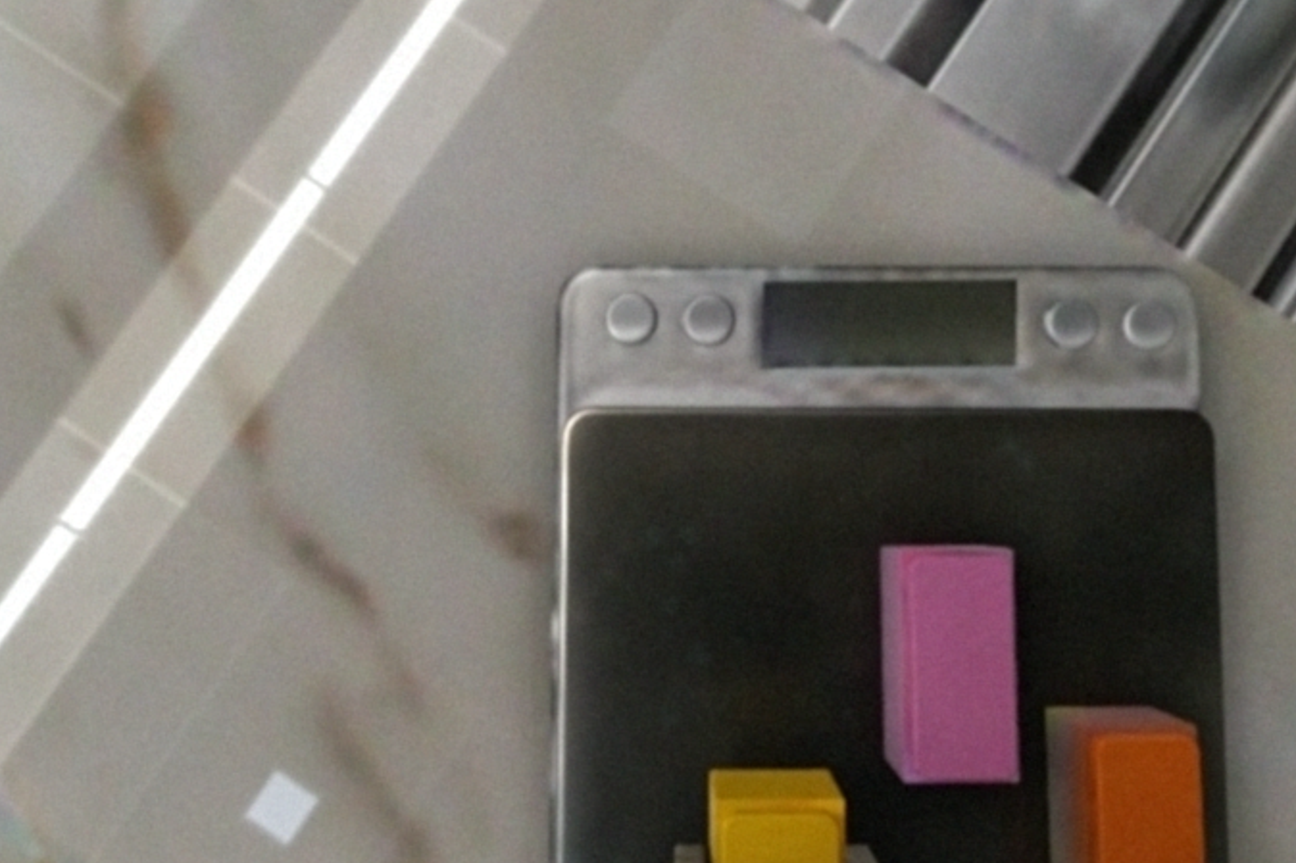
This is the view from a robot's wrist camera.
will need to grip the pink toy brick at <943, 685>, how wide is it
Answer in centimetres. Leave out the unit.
1.8
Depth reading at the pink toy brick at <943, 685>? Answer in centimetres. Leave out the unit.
9.2
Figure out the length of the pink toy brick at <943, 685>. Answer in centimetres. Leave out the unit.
3.1
